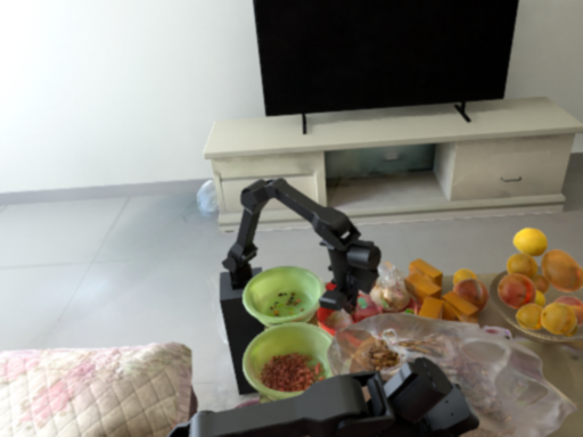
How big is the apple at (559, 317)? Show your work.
Actual span ≈ 7.3 cm
Edge pixels: (559, 302), (559, 334)
Span in the image = 334 - 302 = 32 px
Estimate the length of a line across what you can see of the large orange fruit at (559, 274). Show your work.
Actual span ≈ 9.1 cm
Edge pixels: (551, 283), (574, 259)
Span in the image = √((574 - 551)² + (283 - 259)²) = 33 px
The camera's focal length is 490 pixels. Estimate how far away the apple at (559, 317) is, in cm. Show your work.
Distance from the camera = focal length × actual span / span in the image = 490 × 7.3 / 32 = 111.8 cm
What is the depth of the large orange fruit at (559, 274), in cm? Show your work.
Distance from the camera = focal length × actual span / span in the image = 490 × 9.1 / 33 = 135.1 cm
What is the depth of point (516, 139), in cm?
240.4
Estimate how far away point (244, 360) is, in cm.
120.1
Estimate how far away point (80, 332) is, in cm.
209.4
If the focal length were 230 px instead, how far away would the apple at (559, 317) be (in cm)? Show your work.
Distance from the camera = focal length × actual span / span in the image = 230 × 7.3 / 32 = 52.5 cm
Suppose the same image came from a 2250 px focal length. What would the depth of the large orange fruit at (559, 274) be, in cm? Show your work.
Distance from the camera = focal length × actual span / span in the image = 2250 × 9.1 / 33 = 620.5 cm
